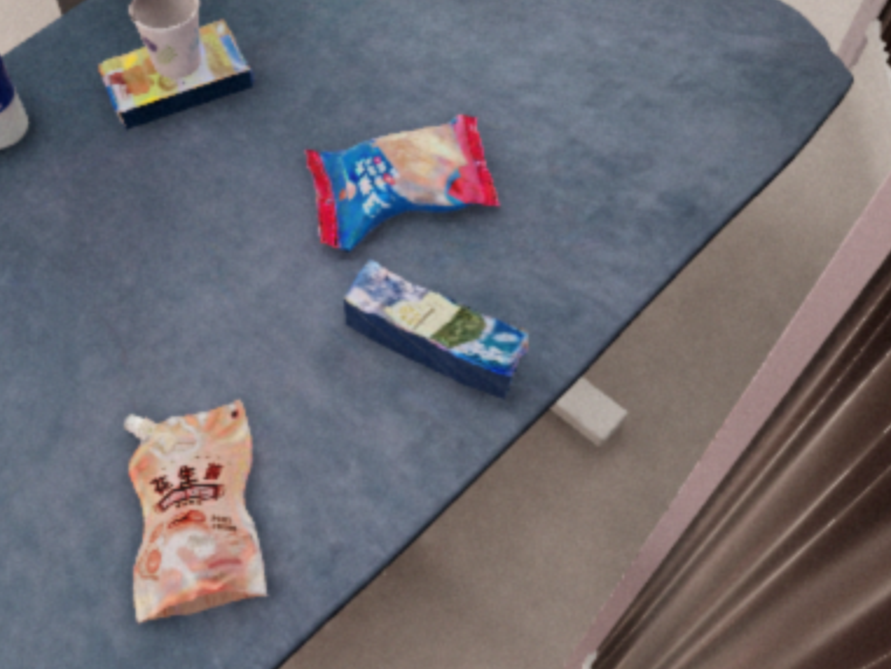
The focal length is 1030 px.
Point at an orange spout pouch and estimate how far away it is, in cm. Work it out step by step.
Position in the image: (190, 492)
Edge pixels: (181, 416), (202, 610)
Size in the image = sqrt((202 - 181)**2 + (610 - 416)**2) = 195 px
Actual size ~ 17.7 cm
Distance from the camera = focal length * actual size / size in the image = 1030 * 17.7 / 195 = 93.5 cm
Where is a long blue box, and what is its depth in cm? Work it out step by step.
Position in the image: (454, 352)
Edge pixels: (348, 291), (516, 367)
Size in the image = sqrt((516 - 348)**2 + (367 - 291)**2) = 184 px
Actual size ~ 17.2 cm
Distance from the camera = focal length * actual size / size in the image = 1030 * 17.2 / 184 = 96.3 cm
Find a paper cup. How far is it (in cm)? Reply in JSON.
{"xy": [153, 17], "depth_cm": 112.4}
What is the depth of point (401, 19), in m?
1.211
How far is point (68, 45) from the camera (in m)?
1.212
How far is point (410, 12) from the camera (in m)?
1.216
